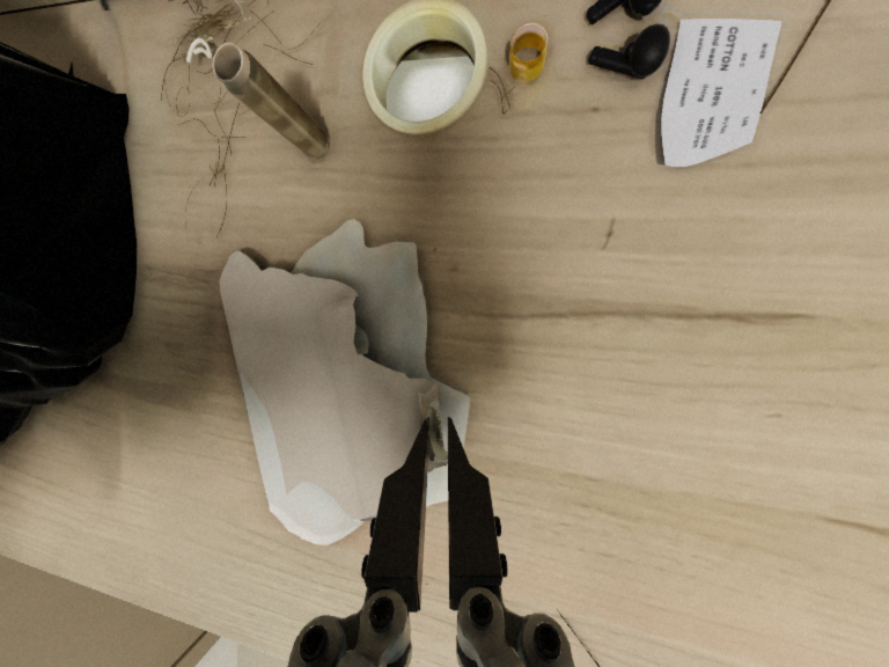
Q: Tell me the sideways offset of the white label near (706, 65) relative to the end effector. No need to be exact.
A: Right 13 centimeters
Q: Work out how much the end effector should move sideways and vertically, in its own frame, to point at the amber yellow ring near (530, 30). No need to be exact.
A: Right 5 centimeters, then up 16 centimeters
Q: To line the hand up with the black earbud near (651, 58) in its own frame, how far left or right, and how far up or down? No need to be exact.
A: Right 10 centimeters, then up 14 centimeters
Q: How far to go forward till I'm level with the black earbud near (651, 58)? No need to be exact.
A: Around 8 centimeters
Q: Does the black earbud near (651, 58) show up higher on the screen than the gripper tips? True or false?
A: True
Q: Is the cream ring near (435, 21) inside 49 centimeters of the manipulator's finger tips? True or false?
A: True
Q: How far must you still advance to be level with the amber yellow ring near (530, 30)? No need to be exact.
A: Around 11 centimeters
